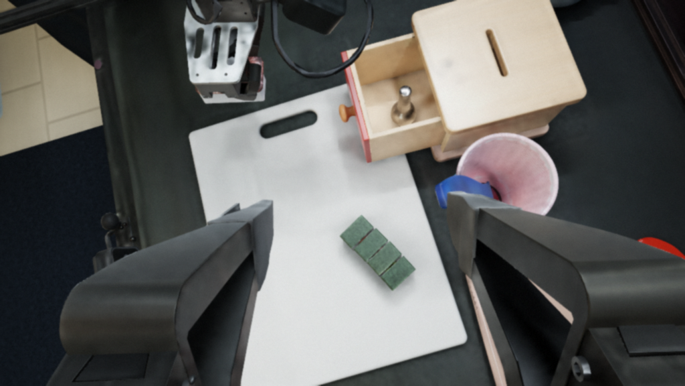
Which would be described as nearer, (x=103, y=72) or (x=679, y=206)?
(x=679, y=206)

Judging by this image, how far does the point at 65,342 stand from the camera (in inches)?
2.77

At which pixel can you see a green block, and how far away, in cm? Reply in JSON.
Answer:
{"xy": [380, 259], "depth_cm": 48.4}

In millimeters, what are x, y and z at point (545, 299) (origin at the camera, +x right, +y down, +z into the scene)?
(55, 29, 115)

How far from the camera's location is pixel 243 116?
0.581 meters

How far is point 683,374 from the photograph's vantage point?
0.063m

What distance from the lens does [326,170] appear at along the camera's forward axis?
0.553m

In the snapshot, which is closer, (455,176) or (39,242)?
(455,176)

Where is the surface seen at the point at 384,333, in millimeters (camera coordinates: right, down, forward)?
(50, 167, 503)

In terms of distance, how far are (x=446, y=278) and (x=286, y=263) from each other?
0.198 m

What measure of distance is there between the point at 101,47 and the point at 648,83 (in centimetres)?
76.8

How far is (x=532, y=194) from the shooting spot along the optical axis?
1.488 ft

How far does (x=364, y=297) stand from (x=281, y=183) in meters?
0.180

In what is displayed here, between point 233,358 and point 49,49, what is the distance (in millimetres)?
1879

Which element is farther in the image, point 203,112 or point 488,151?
point 203,112

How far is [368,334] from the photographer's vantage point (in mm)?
505

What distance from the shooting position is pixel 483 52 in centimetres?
45.4

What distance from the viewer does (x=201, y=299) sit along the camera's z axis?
82 millimetres

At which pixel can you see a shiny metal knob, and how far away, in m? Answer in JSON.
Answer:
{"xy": [403, 108], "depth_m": 0.515}
